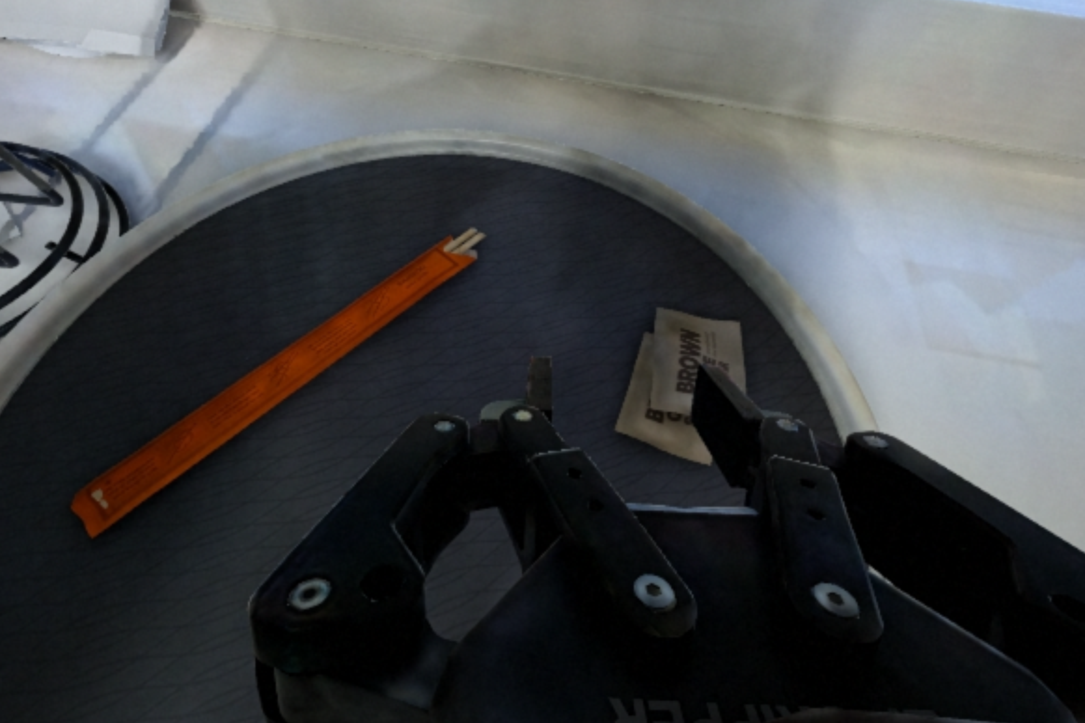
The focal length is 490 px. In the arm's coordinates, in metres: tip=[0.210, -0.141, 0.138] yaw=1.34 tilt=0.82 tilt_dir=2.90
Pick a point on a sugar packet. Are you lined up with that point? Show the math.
Sugar packet: at (681, 427)
Where the gripper would land, going straight down: (587, 447)
Gap right in the image ≈ 0.048 m
Gap up in the image ≈ 0.011 m
Image right, in the arm's axes = (cos(yaw), sin(yaw)) = (cos(1.34), sin(1.34)) = (0.229, 0.973)
Image up, in the arm's axes = (-sin(yaw), cos(yaw)) = (-0.973, 0.229)
Move = gap right × image right + gap up × image up = 0.048 × (0.229, 0.973) + 0.011 × (-0.973, 0.229) = (0.000, 0.049) m
Goal = tip + move = (0.210, -0.141) + (0.000, 0.049) = (0.210, -0.092) m
Distance to move = √(0.000² + 0.049²) = 0.049 m
Lined up (within 0.02 m)? 0.049 ≥ 0.02, so no
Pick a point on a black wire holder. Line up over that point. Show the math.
Black wire holder: at (13, 159)
Where the gripper would land, going straight down: (587, 447)
Gap right in the image ≈ -0.300 m
Gap up in the image ≈ 0.121 m
Image right, in the arm's axes = (cos(yaw), sin(yaw)) = (cos(1.34), sin(1.34)) = (0.229, 0.973)
Image up, in the arm's axes = (-sin(yaw), cos(yaw)) = (-0.973, 0.229)
Move = gap right × image right + gap up × image up = -0.300 × (0.229, 0.973) + 0.121 × (-0.973, 0.229) = (-0.186, -0.264) m
Goal = tip + move = (0.210, -0.141) + (-0.186, -0.264) = (0.024, -0.405) m
Distance to move = √((-0.186)² + (-0.264)²) = 0.323 m
Lined up before moving (within 0.02 m)? 0.323 ≥ 0.02, so no
